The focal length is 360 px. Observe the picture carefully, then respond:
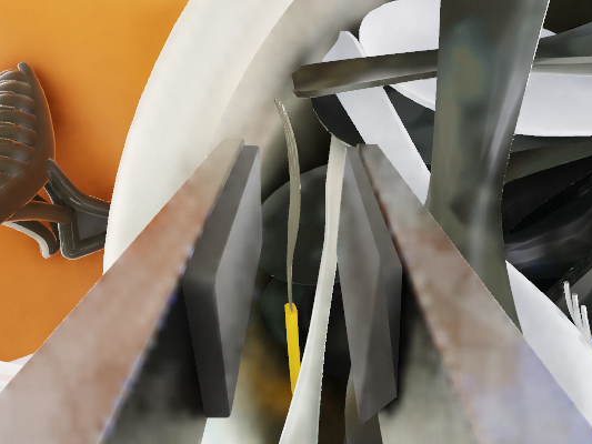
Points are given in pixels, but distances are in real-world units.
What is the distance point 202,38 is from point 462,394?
79mm

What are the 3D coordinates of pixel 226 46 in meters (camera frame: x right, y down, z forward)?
(-0.014, -0.037, 0.076)

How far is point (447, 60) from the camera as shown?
0.284ft

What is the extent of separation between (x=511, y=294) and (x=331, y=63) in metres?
0.081

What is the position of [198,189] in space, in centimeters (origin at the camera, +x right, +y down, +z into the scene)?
(-1.3, -0.4, 5.0)

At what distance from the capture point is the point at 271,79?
0.301ft

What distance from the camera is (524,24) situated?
0.256 ft

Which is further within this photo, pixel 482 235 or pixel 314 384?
pixel 314 384

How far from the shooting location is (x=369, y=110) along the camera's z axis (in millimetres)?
115

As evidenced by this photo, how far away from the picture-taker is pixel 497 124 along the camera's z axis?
3.31 inches

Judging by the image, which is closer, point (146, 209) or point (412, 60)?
point (146, 209)

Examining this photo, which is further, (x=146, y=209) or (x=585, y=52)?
(x=585, y=52)

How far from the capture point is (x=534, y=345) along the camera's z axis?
0.100m

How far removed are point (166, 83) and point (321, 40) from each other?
5.1cm

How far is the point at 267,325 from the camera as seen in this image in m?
0.162

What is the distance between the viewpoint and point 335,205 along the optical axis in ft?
0.451
